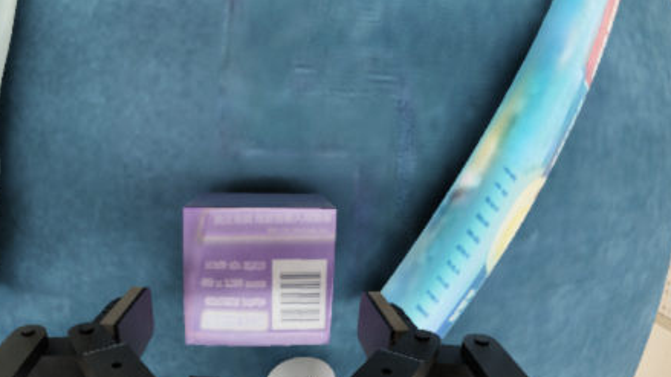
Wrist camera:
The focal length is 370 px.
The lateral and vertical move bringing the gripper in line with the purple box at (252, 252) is 0.1 centimetres left and 2.0 centimetres up.
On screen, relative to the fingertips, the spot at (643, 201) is higher.
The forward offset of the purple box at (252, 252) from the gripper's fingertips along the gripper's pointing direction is 1.3 centimetres.
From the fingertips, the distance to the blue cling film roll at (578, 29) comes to 23.5 centimetres.
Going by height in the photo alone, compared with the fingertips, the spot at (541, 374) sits lower.
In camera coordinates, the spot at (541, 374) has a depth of 24.2 centimetres.
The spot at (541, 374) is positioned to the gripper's right.
